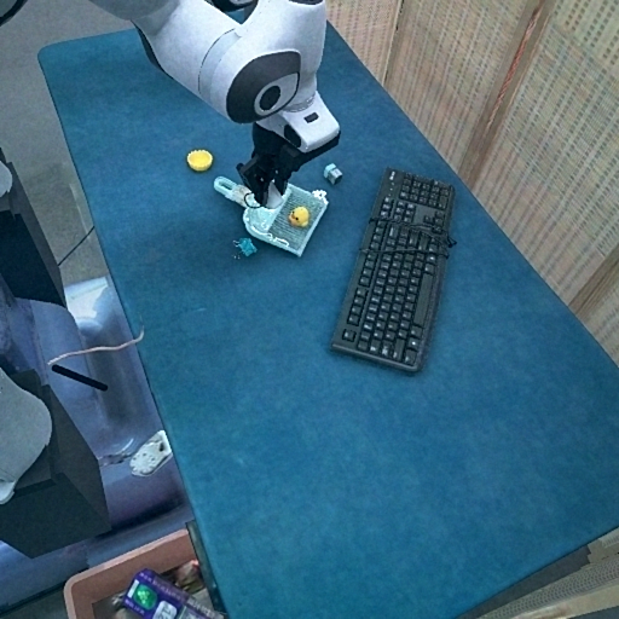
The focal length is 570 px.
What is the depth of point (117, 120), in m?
1.18
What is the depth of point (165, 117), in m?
1.19
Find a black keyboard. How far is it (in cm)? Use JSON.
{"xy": [387, 256], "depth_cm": 100.4}
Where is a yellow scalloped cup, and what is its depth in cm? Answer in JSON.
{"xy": [194, 160], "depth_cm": 112.2}
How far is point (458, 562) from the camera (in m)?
0.75
